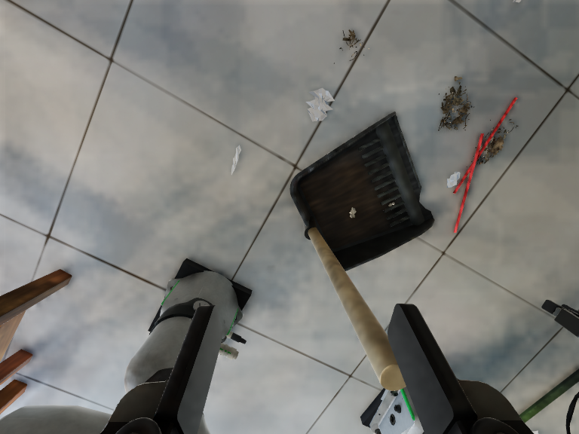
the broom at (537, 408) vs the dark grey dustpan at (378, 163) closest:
dark grey dustpan
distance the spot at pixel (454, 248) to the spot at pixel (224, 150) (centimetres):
57
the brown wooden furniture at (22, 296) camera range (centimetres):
45
